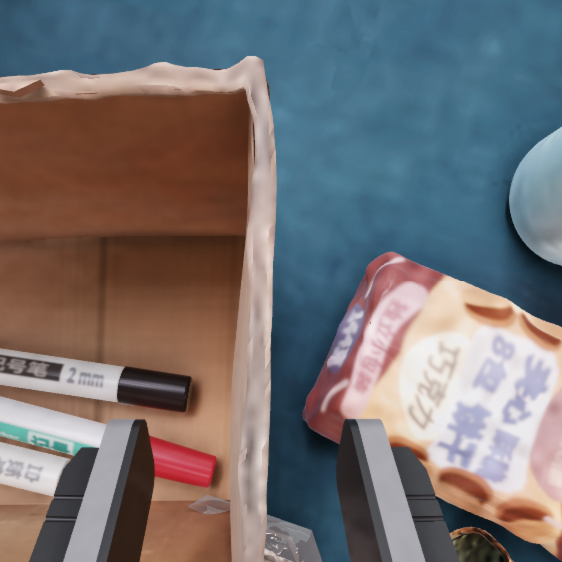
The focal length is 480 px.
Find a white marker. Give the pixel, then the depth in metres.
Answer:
(17, 422), 0.199 metres

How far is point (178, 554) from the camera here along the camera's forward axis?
0.169 meters

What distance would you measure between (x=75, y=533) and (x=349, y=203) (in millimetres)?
190

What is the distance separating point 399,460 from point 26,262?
0.637 ft

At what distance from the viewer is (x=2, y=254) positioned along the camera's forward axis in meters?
0.218

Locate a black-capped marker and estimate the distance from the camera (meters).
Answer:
(66, 381), 0.201 meters

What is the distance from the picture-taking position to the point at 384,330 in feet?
0.610

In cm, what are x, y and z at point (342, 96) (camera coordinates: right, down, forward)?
(2.9, -8.6, 23.6)

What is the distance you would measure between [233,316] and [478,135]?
0.144 m

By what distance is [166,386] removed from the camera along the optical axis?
204mm

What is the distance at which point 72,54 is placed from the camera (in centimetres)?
22.9

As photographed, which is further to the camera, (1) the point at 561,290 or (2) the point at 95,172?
(1) the point at 561,290

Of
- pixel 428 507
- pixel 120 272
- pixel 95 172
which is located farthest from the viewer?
pixel 120 272

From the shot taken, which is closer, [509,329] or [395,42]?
[509,329]

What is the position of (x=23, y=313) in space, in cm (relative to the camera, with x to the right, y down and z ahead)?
(-12.0, 1.5, 21.7)

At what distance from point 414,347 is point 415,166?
96mm

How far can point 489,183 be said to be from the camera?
0.781ft

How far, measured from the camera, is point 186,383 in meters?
0.206

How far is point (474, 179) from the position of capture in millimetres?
238
